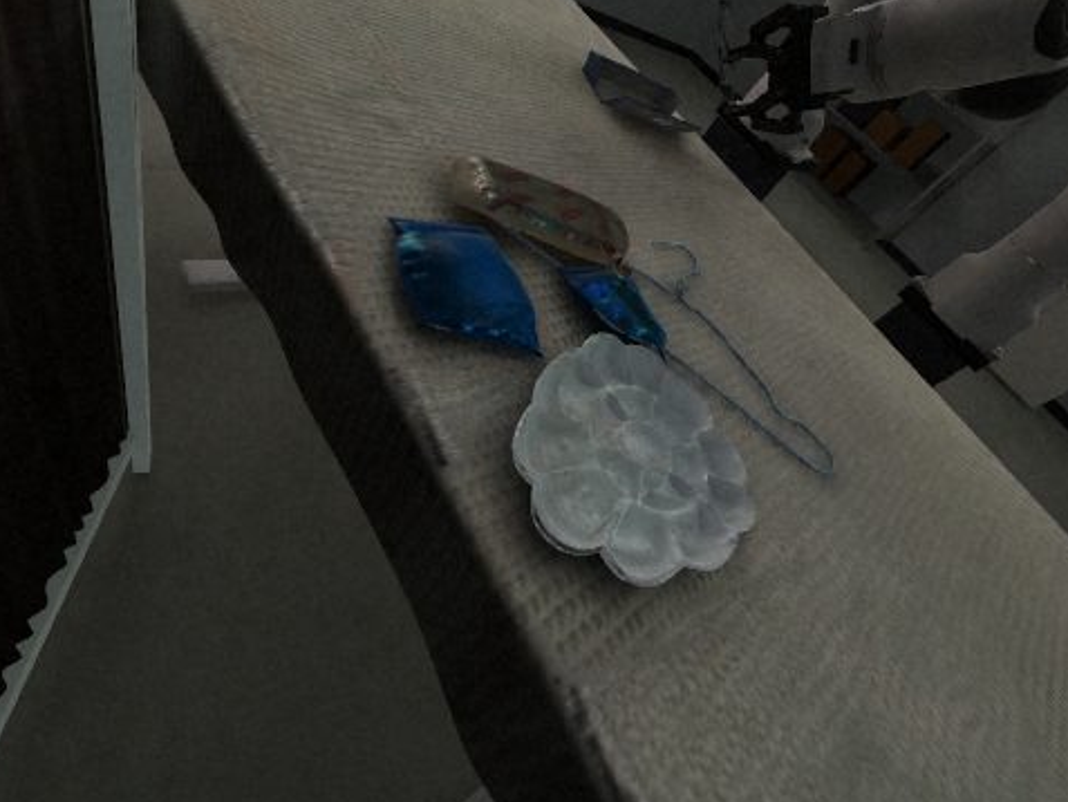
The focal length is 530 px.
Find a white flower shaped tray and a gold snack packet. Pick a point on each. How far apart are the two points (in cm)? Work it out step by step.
White flower shaped tray: pixel (616, 476), depth ~ 33.2 cm
Gold snack packet: pixel (587, 225), depth ~ 44.1 cm
Gap across the image ~ 18.2 cm
Depth gap = 44.1 - 33.2 = 10.9 cm
Total distance = sqrt(gap across the image**2 + depth gap**2) = sqrt(18.2**2 + 10.9**2) = 21.2 cm
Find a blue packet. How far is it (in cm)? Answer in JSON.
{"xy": [473, 276], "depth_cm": 34.9}
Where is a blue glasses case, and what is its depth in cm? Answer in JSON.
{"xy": [598, 70], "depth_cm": 76.3}
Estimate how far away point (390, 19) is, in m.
0.586
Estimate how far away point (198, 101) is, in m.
0.381
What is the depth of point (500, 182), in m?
0.415
